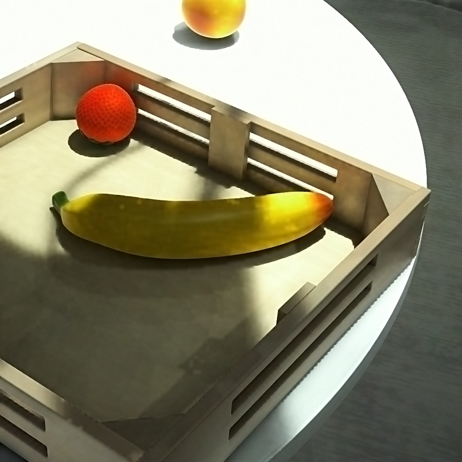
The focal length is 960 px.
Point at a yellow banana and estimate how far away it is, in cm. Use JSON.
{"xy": [269, 220], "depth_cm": 59.8}
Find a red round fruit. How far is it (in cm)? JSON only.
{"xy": [117, 113], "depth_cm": 68.2}
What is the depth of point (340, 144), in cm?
73.9
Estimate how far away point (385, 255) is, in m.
0.58
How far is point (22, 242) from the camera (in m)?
0.61
